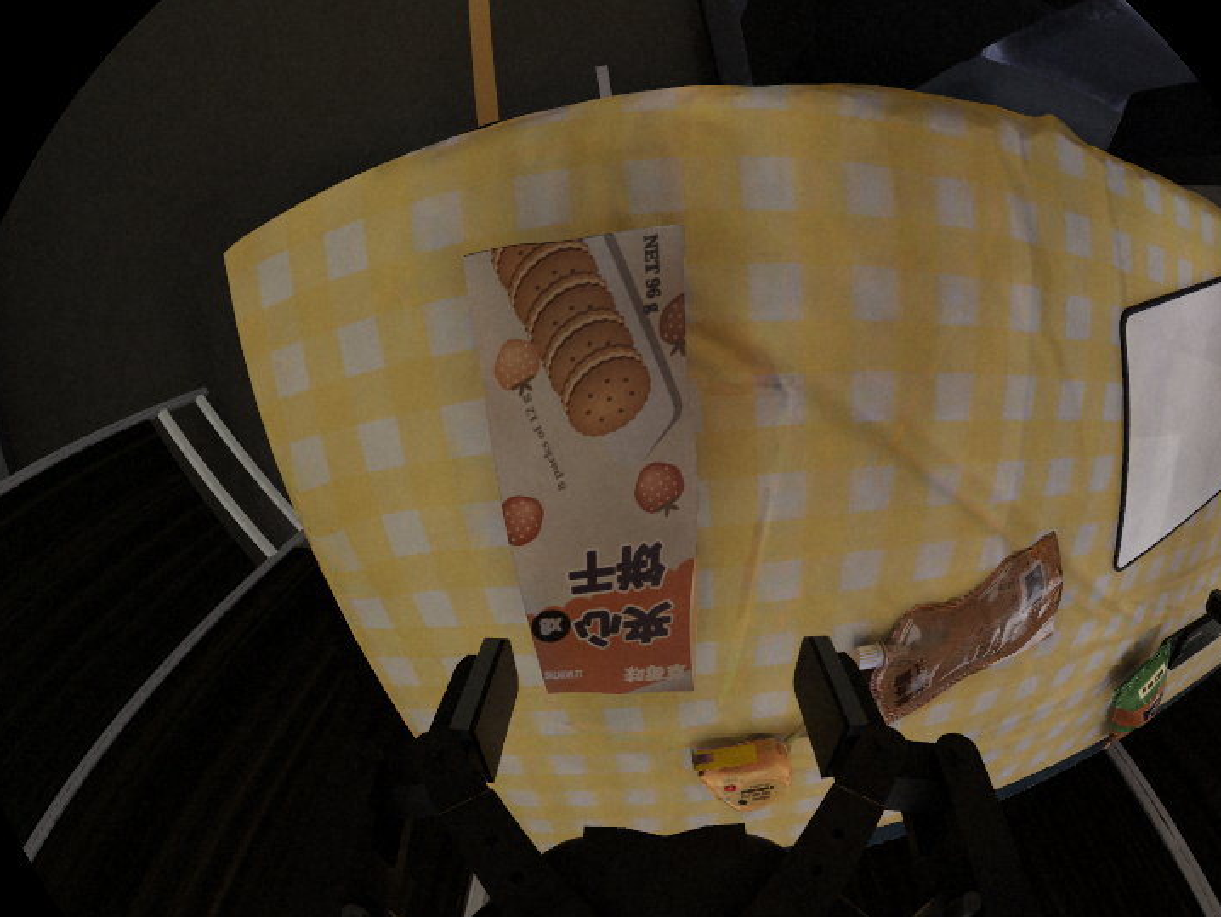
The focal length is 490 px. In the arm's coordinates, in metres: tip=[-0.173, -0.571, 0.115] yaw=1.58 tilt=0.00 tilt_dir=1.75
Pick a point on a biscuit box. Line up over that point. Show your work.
Biscuit box: at (609, 398)
Spot straight below the gripper: (651, 538)
Offset right in the image ≈ -0.017 m
Offset up in the image ≈ 0.060 m
Image right, in the arm's axes = (cos(yaw), sin(yaw)) = (cos(1.58), sin(1.58)) = (-0.009, 1.000)
Image up, in the arm's axes = (-sin(yaw), cos(yaw)) = (-1.000, -0.009)
Move = offset right * image right + offset up * image up = -0.017 * (-0.009, 1.000) + 0.060 * (-1.000, -0.009) = (-0.060, -0.018) m
New position = tip + move = (-0.173, -0.571) + (-0.060, -0.018) = (-0.233, -0.589) m
Length of the move = sqrt((-0.060)^2 + (-0.018)^2) = 0.063 m
Already lined up (within 0.02 m)? 0.063 >= 0.02, so no
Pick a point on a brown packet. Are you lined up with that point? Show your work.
Brown packet: at (1026, 584)
Spot straight below the gripper: (651, 538)
Offset right in the image ≈ 0.273 m
Offset up in the image ≈ -0.064 m
Image right, in the arm's axes = (cos(yaw), sin(yaw)) = (cos(1.58), sin(1.58)) = (-0.009, 1.000)
Image up, in the arm's axes = (-sin(yaw), cos(yaw)) = (-1.000, -0.009)
Move = offset right * image right + offset up * image up = 0.273 * (-0.009, 1.000) + (-0.064) * (-1.000, -0.009) = (0.062, 0.274) m
New position = tip + move = (-0.173, -0.571) + (0.062, 0.274) = (-0.111, -0.297) m
Length of the move = sqrt(0.062^2 + 0.274^2) = 0.281 m
Lined up (within 0.02 m)? 0.281 >= 0.02, so no
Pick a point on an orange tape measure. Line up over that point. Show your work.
Orange tape measure: at (752, 774)
Spot straight below the gripper: (651, 538)
Offset right in the image ≈ 0.076 m
Offset up in the image ≈ -0.207 m
Image right, in the arm's axes = (cos(yaw), sin(yaw)) = (cos(1.58), sin(1.58)) = (-0.009, 1.000)
Image up, in the arm's axes = (-sin(yaw), cos(yaw)) = (-1.000, -0.009)
Move = offset right * image right + offset up * image up = 0.076 * (-0.009, 1.000) + (-0.207) * (-1.000, -0.009) = (0.206, 0.078) m
New position = tip + move = (-0.173, -0.571) + (0.206, 0.078) = (0.033, -0.493) m
Length of the move = sqrt(0.206^2 + 0.078^2) = 0.220 m
Already lined up (within 0.02 m)? 0.220 >= 0.02, so no
